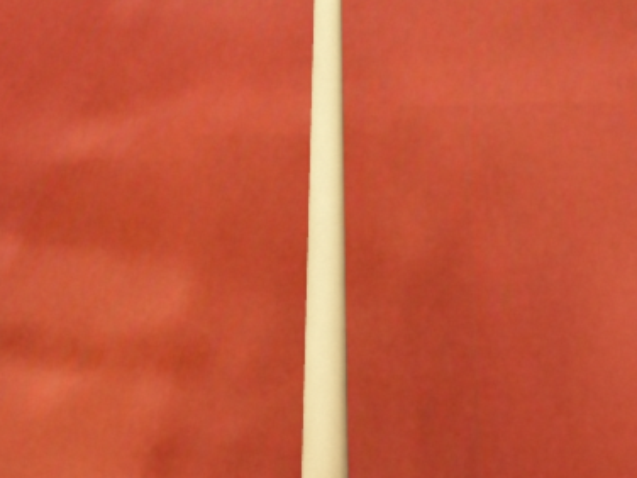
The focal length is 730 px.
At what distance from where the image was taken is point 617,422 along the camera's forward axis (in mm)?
170

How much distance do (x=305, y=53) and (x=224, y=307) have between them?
0.314ft

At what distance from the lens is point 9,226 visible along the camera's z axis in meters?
0.233

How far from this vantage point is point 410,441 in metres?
0.176

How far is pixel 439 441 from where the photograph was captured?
17.5 cm

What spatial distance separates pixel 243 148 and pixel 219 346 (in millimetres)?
67

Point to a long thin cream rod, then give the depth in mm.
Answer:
[331, 392], 119 mm

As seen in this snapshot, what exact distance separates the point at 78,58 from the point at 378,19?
4.37 inches

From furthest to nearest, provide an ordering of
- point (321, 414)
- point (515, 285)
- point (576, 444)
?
point (515, 285) → point (576, 444) → point (321, 414)

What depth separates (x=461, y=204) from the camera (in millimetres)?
206

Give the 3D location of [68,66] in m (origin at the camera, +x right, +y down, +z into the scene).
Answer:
(-0.092, -0.063, 0.266)

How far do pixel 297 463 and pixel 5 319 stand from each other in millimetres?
98

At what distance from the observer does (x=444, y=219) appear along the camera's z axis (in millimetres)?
205

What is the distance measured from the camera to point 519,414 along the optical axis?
17.5 cm

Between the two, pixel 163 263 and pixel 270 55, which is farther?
pixel 270 55

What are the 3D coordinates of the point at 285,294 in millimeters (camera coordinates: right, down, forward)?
(-9, 15, 202)

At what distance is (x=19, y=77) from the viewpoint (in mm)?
269

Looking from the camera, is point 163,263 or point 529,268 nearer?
point 529,268
